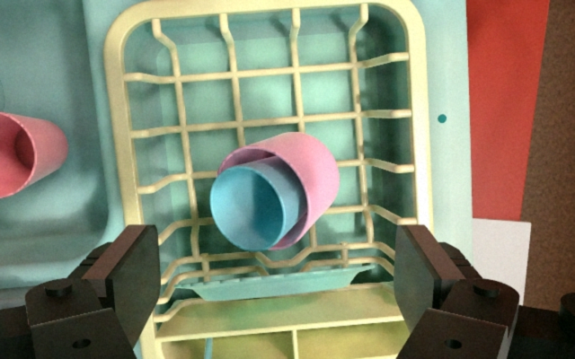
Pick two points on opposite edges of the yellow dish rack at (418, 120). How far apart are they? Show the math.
Physical size ≈ 13.9 cm
Edges: (116, 157), (428, 119)
Size in the image = sqrt((428 - 116)^2 + (157 - 119)^2) = 314 px
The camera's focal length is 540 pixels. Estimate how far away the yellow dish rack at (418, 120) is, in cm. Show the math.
Distance = focal length * physical size / size in the image = 540 * 13.9 / 314 = 23.9 cm
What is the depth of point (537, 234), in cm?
114.3
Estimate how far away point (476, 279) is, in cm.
10.4
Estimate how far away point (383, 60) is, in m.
0.24
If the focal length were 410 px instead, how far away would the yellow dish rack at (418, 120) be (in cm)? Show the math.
Distance = focal length * physical size / size in the image = 410 * 13.9 / 314 = 18.1 cm
